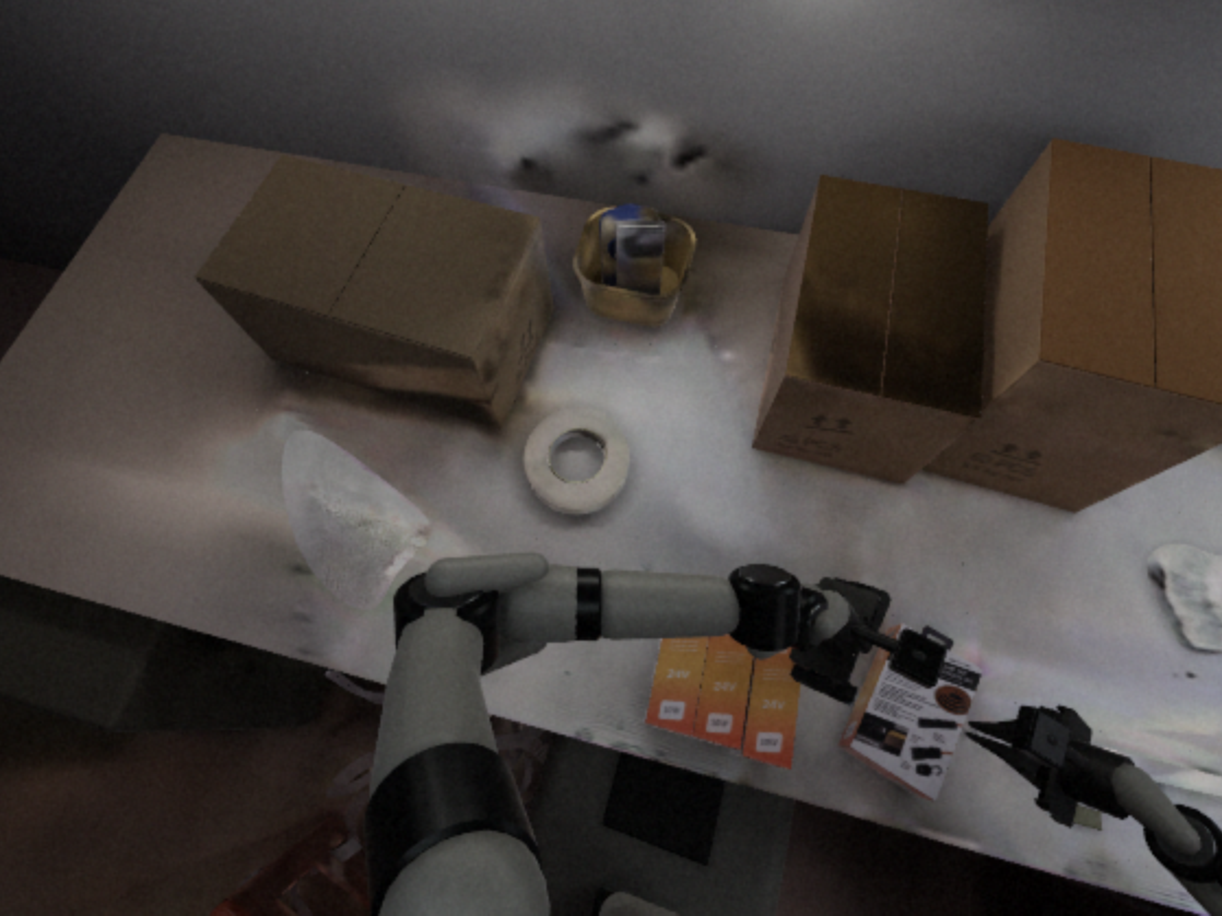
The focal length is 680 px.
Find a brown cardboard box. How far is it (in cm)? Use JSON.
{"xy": [460, 276], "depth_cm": 91.1}
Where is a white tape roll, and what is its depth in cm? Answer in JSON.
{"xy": [541, 460], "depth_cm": 100.4}
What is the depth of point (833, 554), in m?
0.95
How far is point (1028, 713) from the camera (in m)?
0.65
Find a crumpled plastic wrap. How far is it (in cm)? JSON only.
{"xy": [1185, 589], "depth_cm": 89.4}
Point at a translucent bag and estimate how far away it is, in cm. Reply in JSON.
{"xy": [344, 556], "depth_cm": 98.2}
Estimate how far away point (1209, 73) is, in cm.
80.3
